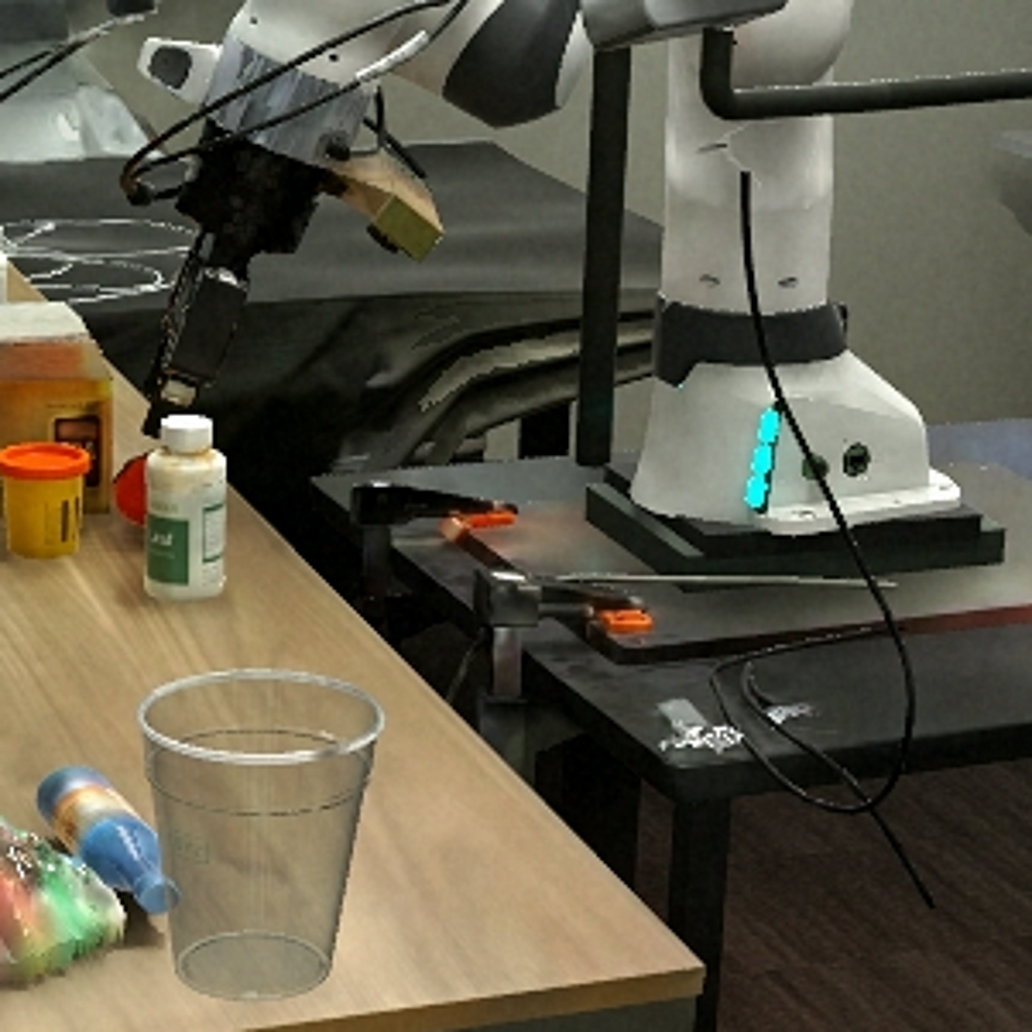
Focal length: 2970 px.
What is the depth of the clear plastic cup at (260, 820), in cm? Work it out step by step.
Physical size: about 13.0 cm
Opposite edges: (260, 668), (260, 1001)
Apparent size = 1001 - 668 = 333 px
Distance from the camera = focal length * physical size / apparent size = 2970 * 13.0 / 333 = 115.9 cm
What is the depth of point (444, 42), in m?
1.653
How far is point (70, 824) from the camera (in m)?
1.216
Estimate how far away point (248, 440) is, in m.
2.694
